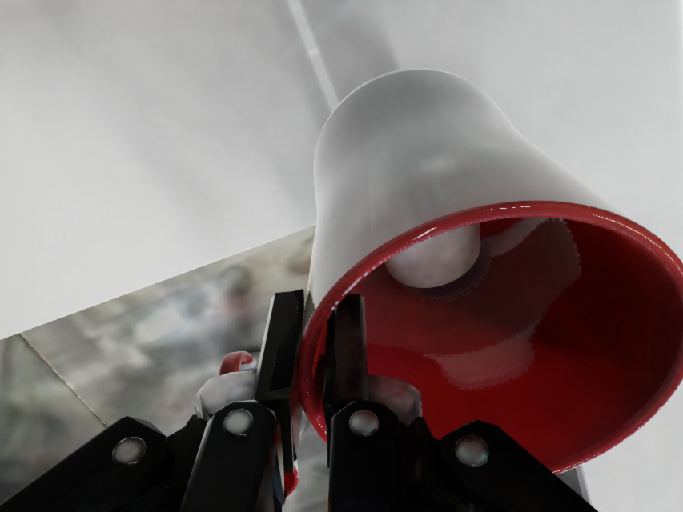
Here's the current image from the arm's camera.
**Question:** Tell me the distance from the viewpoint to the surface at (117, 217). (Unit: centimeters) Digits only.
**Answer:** 27.2

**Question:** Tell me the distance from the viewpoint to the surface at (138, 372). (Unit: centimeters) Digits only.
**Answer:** 56.0

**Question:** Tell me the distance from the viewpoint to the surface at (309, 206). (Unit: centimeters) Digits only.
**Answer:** 27.4

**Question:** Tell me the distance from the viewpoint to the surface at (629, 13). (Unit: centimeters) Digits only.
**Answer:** 23.3

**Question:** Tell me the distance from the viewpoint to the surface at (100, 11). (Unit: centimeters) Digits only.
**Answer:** 22.4

